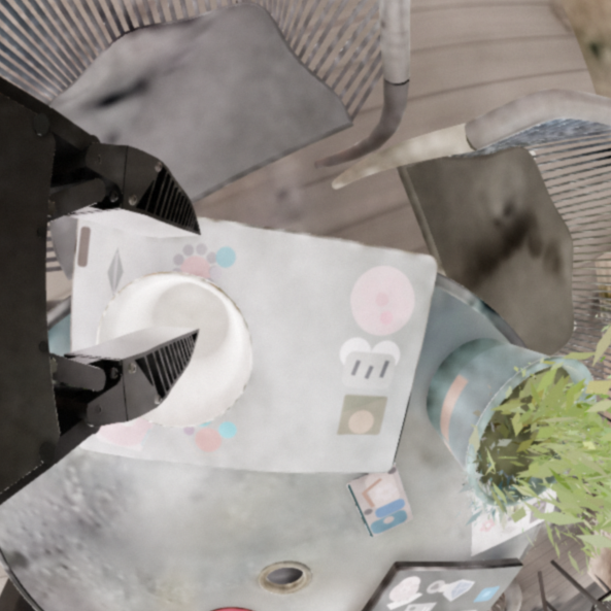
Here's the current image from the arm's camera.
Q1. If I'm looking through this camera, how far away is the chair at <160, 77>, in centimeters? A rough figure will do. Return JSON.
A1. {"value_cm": 54}

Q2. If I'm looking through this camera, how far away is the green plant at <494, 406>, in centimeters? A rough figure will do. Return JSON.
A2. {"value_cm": 26}

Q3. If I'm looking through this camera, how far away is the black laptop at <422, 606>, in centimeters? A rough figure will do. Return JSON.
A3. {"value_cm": 42}

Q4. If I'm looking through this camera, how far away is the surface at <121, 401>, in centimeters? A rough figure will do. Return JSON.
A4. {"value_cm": 12}

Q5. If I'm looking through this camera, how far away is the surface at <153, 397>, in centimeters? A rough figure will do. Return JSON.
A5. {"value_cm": 14}

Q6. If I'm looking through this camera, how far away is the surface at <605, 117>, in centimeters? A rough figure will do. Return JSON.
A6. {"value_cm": 36}

